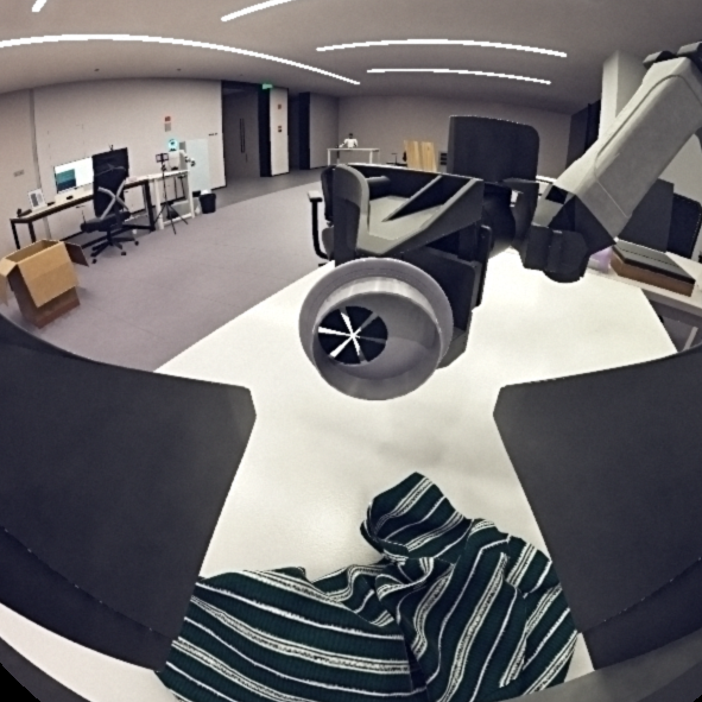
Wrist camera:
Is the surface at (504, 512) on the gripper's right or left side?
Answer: right
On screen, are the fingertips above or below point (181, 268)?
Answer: below
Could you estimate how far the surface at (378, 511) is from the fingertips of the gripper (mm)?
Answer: 158
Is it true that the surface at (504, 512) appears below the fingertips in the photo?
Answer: yes
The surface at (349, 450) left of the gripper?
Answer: yes
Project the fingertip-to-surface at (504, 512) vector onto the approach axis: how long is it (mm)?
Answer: 56
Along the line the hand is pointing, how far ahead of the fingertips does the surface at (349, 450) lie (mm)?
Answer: 128
